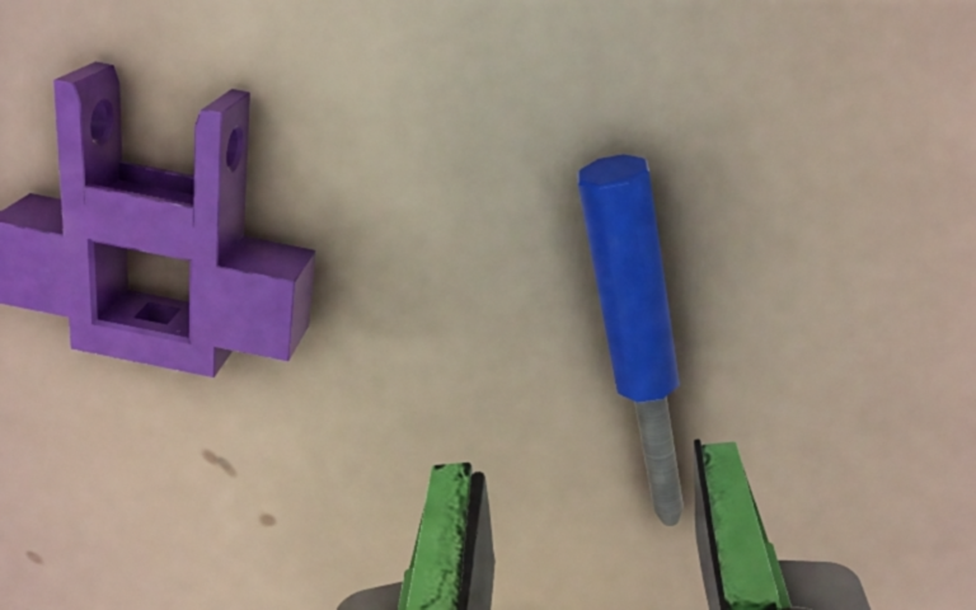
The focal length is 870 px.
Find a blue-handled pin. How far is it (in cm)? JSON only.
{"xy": [629, 189], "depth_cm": 17.9}
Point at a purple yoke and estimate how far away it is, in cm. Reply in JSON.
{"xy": [87, 231], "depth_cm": 19.8}
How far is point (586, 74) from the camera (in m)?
0.189
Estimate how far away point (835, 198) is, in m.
0.196
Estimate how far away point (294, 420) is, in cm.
24.0
